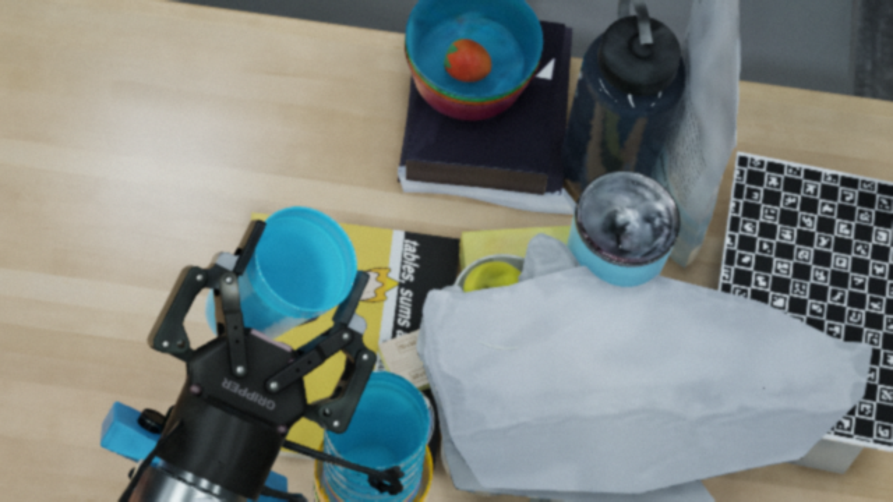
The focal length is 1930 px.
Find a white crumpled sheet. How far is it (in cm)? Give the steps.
Location: (692, 360)
Edge pixels: (417, 352), (859, 400)
Apparent size = √((859 - 417)² + (400 - 352)²) = 445 px
Real size ≈ 37.2 cm
Depth = focal length × real size / apparent size = 1930 × 37.2 / 445 = 161.3 cm
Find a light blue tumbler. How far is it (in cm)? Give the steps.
Location: (606, 226)
Edge pixels: (598, 277), (648, 175)
Apparent size = √((648 - 598)² + (277 - 175)²) = 114 px
Real size ≈ 9.5 cm
Depth = focal length × real size / apparent size = 1930 × 9.5 / 114 = 160.8 cm
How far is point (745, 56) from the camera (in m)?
3.12
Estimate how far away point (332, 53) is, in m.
1.86
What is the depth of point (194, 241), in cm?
175.7
